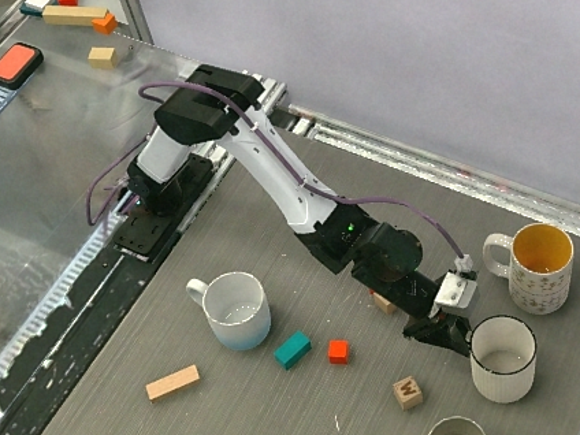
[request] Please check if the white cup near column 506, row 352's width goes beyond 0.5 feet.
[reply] nope
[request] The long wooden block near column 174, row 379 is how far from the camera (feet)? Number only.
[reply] 4.8
